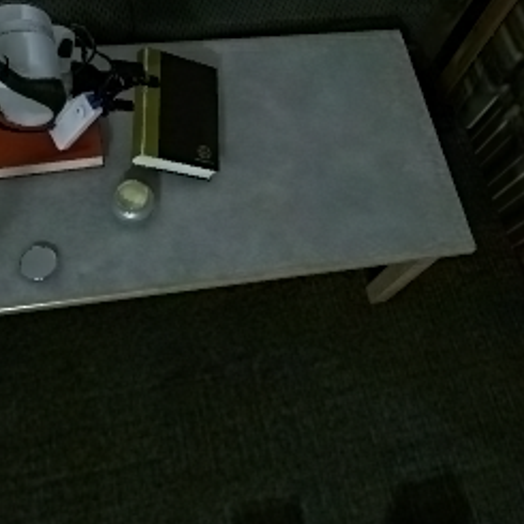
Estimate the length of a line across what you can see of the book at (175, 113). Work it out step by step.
True size ~ 17.0 cm
Endpoints: (132, 111), (218, 116)
Apparent size = sqrt((218 - 132)**2 + (116 - 111)**2) = 86 px
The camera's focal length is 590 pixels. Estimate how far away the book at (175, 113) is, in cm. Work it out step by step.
Depth = focal length * true size / apparent size = 590 * 17.0 / 86 = 116.6 cm
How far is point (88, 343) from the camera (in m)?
1.433
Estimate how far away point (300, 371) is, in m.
1.464
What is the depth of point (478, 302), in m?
1.595
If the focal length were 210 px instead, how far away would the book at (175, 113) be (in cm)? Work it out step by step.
Depth = focal length * true size / apparent size = 210 * 17.0 / 86 = 41.5 cm
